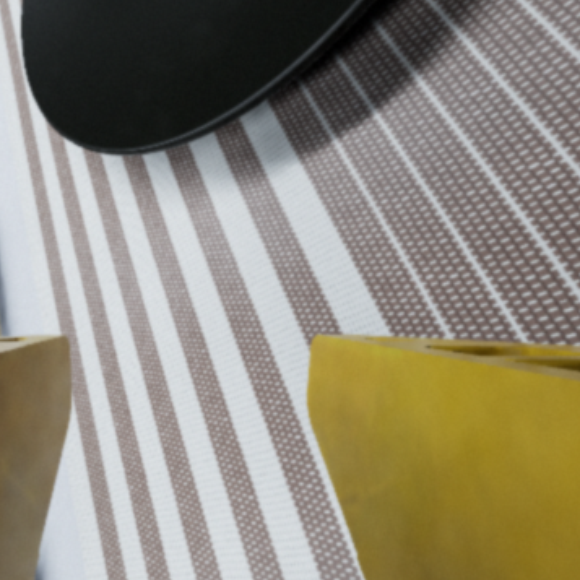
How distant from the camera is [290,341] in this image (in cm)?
14.3

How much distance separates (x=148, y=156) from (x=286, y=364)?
0.100 metres

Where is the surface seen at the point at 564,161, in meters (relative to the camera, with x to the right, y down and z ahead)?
(0.055, -0.030, 0.117)

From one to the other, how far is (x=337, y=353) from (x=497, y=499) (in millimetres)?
28

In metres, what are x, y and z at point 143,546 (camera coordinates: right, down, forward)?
(-0.056, 0.091, 0.164)

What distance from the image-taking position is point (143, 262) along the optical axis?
0.563ft

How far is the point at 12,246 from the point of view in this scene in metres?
0.222

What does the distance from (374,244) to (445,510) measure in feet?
0.299

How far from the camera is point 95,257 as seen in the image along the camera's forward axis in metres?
0.185

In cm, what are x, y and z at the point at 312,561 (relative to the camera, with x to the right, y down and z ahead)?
(0.2, 7.2, 13.8)

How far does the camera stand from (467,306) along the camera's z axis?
124 mm

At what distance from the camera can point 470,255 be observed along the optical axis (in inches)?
4.88

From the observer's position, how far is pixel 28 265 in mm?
213

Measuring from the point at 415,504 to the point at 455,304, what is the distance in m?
0.078

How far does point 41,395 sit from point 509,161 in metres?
0.114

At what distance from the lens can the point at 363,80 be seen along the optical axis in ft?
0.447

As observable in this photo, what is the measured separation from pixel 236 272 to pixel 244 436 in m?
0.052

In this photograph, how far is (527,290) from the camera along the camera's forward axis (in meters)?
0.119
